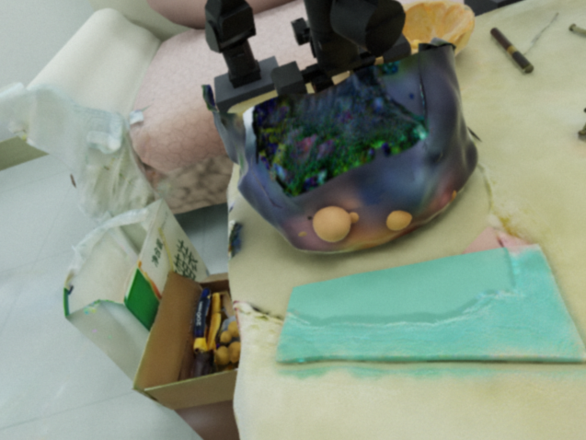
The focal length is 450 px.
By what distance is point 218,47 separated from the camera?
0.837 m

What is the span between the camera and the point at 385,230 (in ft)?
1.435

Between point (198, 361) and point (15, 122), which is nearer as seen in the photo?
point (198, 361)

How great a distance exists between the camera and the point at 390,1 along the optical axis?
465 millimetres

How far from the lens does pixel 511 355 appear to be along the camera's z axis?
335mm

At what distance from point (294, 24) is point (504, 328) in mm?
471

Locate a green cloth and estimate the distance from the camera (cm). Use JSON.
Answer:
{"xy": [433, 305], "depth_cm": 38.7}

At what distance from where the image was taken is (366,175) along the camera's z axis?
1.335 ft

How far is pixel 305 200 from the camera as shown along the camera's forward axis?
42.1 centimetres

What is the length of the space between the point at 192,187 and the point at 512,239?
89.2 centimetres

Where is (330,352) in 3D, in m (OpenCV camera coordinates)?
(0.032, 0.112, 0.383)

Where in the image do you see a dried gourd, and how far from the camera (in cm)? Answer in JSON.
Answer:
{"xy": [337, 224], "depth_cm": 41.7}

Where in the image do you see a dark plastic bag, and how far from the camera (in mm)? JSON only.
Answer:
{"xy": [407, 123], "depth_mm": 403}

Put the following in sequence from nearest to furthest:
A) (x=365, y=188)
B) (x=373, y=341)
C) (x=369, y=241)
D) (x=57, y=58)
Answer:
1. (x=373, y=341)
2. (x=365, y=188)
3. (x=369, y=241)
4. (x=57, y=58)

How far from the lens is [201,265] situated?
3.386 feet

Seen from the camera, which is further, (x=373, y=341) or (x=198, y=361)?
(x=198, y=361)

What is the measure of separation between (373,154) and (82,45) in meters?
1.131

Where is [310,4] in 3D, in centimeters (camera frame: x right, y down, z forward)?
(2.0, -25.0, 52.4)

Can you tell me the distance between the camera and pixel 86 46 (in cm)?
123.5

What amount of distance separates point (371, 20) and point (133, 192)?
867mm
